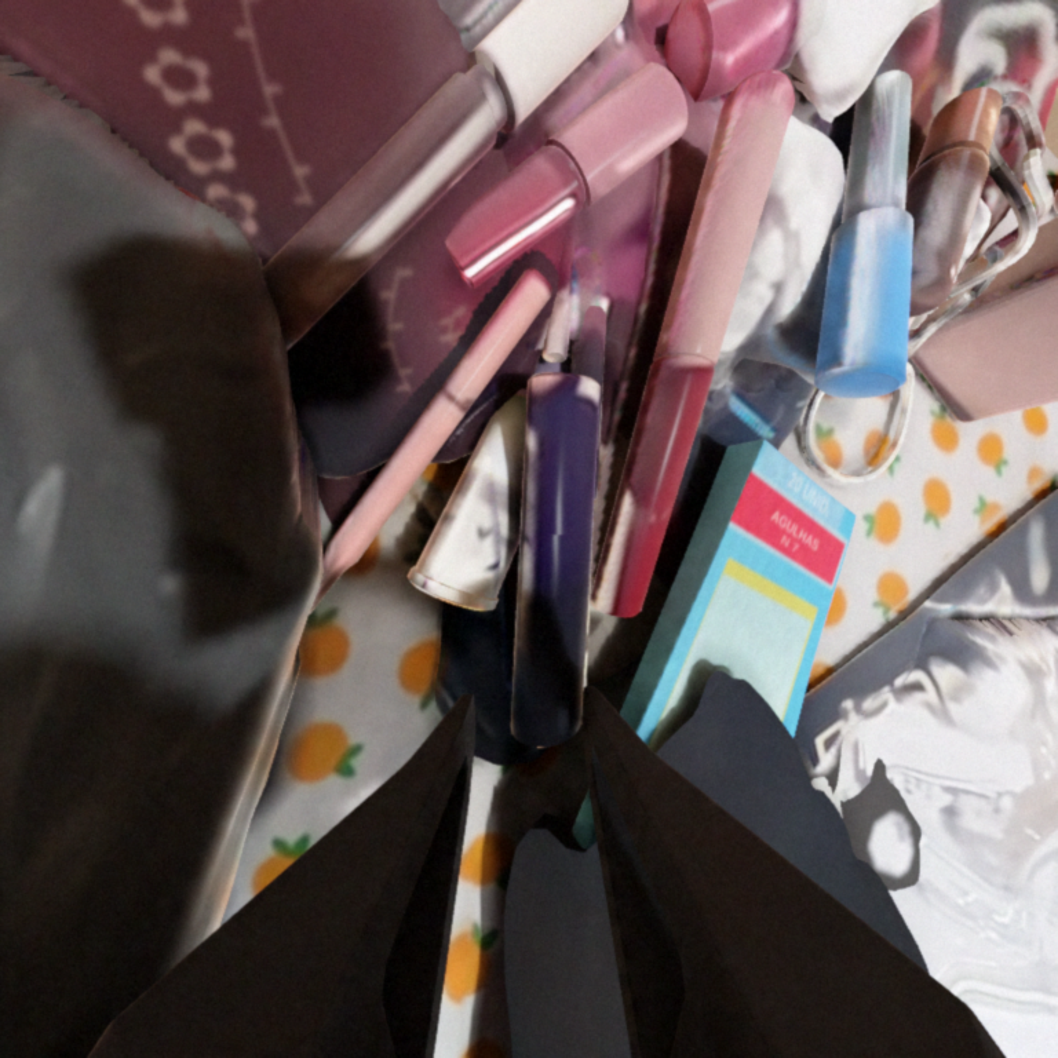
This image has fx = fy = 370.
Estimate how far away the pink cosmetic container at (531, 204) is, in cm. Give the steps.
True size ≈ 3.4 cm
Edge pixels: (453, 259), (575, 167)
Size in the image = √((575 − 453)² + (259 − 167)²) = 153 px
Distance = focal length × true size / size in the image = 370 × 3.4 / 153 = 8.2 cm
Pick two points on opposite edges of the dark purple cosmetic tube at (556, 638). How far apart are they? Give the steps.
True size ≈ 2.0 cm
Edge pixels: (515, 636), (586, 640)
Size in the image = √((586 − 515)² + (640 − 636)²) = 71 px
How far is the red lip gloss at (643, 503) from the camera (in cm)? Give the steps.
True size ≈ 7.2 cm
Edge pixels: (612, 615), (686, 354)
Size in the image = √((686 − 612)² + (615 − 354)²) = 271 px
Distance = focal length × true size / size in the image = 370 × 7.2 / 271 = 9.8 cm
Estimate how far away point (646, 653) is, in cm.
11.3
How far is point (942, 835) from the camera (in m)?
0.156
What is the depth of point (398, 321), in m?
0.091
